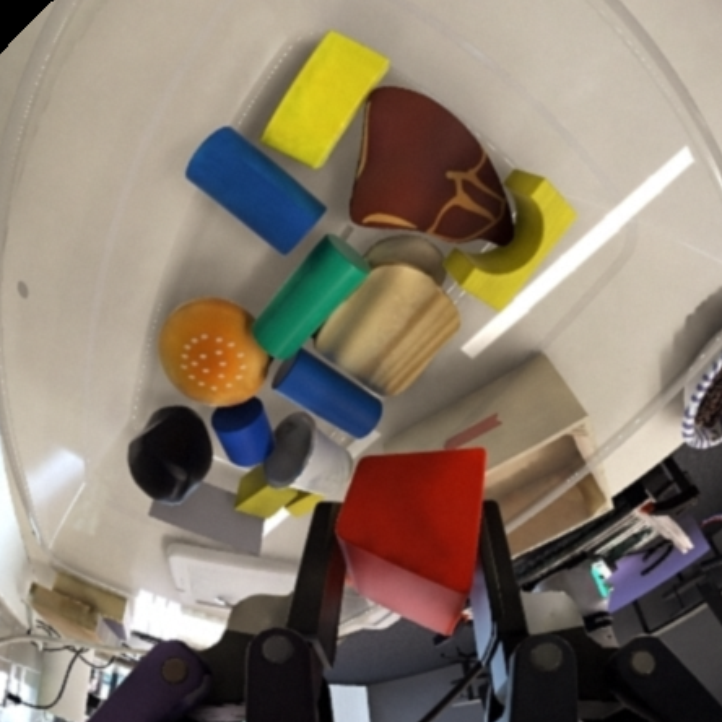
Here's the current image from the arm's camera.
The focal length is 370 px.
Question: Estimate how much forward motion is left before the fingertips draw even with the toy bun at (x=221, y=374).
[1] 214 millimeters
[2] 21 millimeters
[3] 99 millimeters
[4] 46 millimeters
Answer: [3]

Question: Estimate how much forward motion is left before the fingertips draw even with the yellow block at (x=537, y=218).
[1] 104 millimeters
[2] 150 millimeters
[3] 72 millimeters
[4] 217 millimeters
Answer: [1]

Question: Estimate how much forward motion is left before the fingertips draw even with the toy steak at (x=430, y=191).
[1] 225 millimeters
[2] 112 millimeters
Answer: [2]

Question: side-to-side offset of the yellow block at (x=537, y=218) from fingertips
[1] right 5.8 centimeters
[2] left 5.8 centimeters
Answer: [1]

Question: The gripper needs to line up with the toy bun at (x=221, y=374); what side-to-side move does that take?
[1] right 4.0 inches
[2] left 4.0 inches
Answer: [2]

